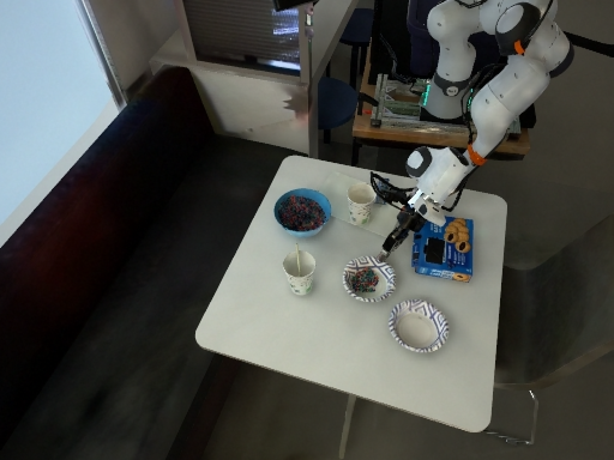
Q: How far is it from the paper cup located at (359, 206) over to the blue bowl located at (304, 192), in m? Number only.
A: 0.20
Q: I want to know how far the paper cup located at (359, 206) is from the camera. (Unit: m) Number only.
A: 1.34
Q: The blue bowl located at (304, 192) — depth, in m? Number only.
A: 1.45
